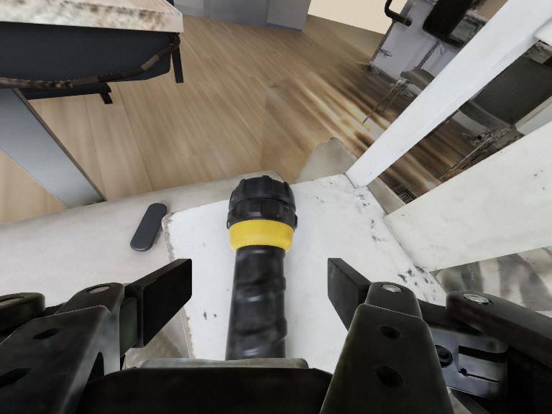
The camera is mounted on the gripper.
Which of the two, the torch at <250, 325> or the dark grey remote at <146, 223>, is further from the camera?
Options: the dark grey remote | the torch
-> the dark grey remote
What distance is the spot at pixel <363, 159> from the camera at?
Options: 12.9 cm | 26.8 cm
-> 26.8 cm
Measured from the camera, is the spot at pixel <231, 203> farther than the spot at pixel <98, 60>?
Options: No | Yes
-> No
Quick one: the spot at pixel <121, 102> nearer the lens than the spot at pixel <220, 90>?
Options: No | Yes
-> Yes
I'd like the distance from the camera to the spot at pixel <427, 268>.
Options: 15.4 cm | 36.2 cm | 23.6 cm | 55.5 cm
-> 23.6 cm
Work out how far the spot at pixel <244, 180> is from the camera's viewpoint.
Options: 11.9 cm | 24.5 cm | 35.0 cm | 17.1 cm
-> 17.1 cm
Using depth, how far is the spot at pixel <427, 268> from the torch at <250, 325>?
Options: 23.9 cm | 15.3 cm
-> 23.9 cm
